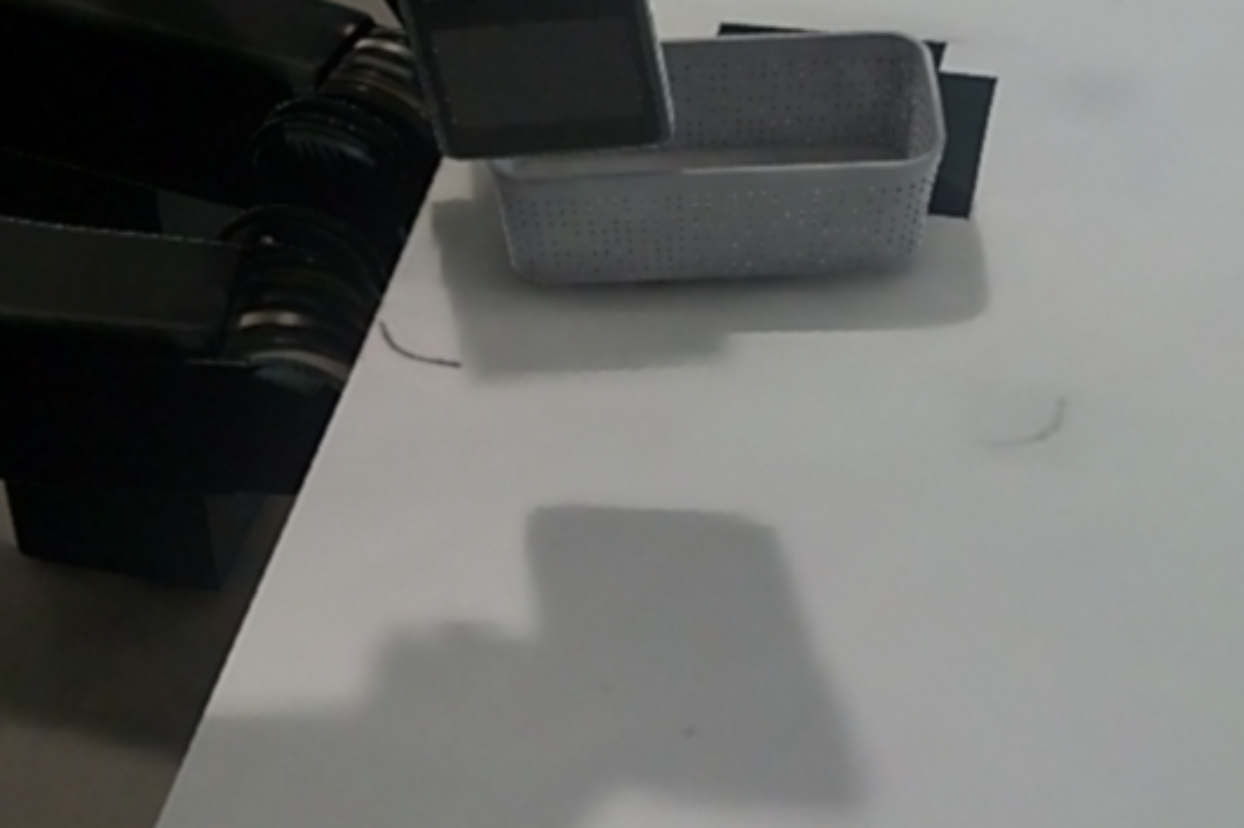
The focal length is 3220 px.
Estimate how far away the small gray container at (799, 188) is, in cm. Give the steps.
Real span ≈ 18.7 cm
Edge pixels: (488, 165), (943, 147)
Span in pixels = √((943 − 488)² + (165 − 147)²) = 455 px
Depth = focal length × real span ÷ span in pixels = 3220 × 18.7 ÷ 455 = 132.3 cm
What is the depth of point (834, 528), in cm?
121.7
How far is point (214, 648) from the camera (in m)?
2.249
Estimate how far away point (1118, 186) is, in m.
1.357
